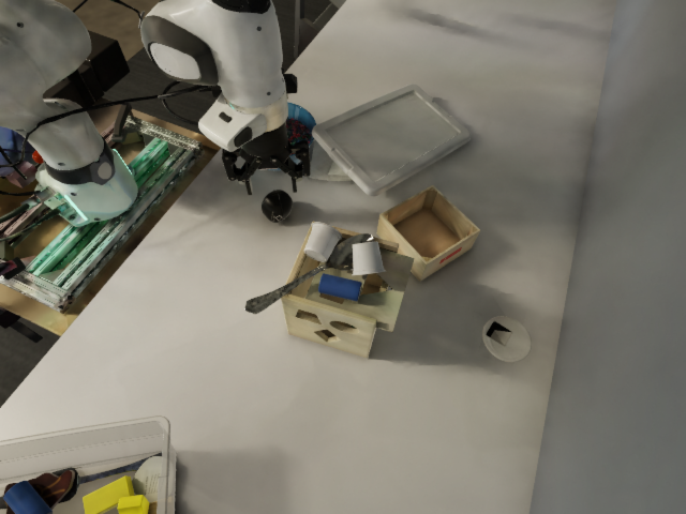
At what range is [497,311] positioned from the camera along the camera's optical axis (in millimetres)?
750

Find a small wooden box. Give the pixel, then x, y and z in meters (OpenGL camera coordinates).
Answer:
(429, 226), at (0.171, 0.061, -0.840)

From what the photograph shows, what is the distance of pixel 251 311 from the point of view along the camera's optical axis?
57.3cm

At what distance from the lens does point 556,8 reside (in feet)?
4.290

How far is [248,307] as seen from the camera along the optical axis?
57.5 centimetres

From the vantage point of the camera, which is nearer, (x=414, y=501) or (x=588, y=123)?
(x=414, y=501)

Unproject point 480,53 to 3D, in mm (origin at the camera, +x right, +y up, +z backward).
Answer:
(380, 563, -1167)

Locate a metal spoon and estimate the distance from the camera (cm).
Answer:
(258, 303), 58.2 cm

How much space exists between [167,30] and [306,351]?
492 mm

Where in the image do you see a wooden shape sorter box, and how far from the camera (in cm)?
[303,324], 65.7 cm

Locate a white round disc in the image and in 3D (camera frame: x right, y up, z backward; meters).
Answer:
(502, 345), at (0.268, -0.149, -0.713)

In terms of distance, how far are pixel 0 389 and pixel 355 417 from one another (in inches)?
68.30

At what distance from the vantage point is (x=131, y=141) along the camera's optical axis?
1105 mm

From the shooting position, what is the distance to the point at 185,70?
1.746 ft

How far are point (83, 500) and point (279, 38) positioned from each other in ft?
2.142

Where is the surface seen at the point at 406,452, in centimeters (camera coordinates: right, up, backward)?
(9.4, -28.8, -62.3)

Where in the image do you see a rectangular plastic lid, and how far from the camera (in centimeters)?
[373,141], 89.6 centimeters

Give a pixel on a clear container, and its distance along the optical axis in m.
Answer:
(71, 449), 0.552 m

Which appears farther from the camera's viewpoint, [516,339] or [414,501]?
[516,339]

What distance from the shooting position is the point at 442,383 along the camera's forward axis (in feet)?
2.225

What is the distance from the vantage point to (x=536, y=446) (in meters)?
0.633
